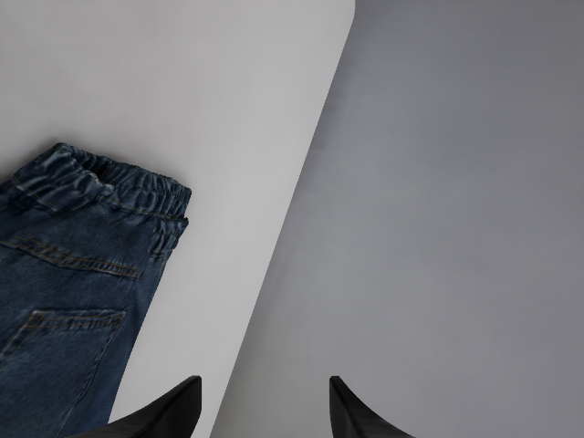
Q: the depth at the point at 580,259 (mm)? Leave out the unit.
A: 400
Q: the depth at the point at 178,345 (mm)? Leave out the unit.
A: 386
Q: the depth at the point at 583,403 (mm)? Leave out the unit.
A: 403
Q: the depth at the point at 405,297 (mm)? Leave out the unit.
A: 505
